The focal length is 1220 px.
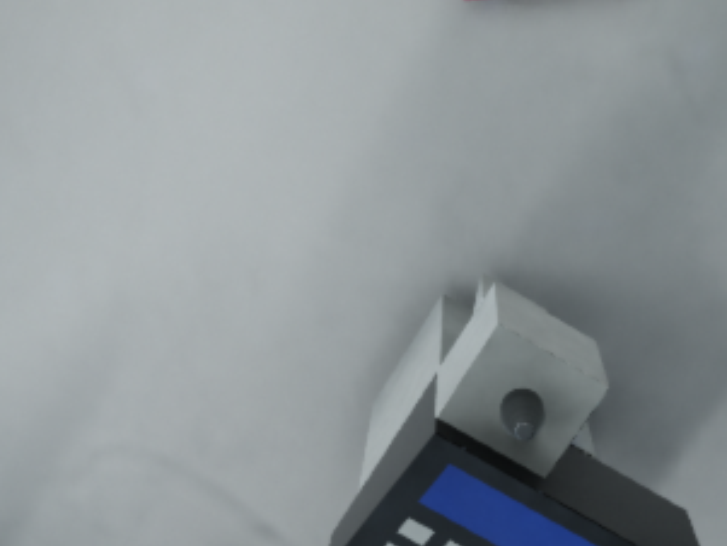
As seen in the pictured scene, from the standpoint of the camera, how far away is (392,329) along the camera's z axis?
26.1 cm

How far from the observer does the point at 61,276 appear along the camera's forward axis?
0.863ft

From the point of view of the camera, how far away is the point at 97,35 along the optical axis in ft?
0.811

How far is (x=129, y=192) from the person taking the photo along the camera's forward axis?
256 millimetres

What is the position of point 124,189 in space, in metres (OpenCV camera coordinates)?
(-0.050, -0.017, 0.256)

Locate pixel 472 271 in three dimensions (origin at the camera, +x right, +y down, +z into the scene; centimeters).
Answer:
(2.3, 0.0, 25.6)

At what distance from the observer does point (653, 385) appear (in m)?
0.260

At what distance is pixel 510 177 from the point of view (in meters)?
0.249

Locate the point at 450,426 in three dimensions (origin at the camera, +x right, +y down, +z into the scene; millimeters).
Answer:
(14, 25, 197)

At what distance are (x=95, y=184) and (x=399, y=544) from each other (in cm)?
10.2

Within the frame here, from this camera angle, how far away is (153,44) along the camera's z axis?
247 millimetres

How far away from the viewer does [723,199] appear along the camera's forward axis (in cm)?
24.7

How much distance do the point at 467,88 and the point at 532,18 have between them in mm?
19

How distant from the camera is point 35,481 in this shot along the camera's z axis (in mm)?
278

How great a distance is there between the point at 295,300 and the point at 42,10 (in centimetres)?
7.9
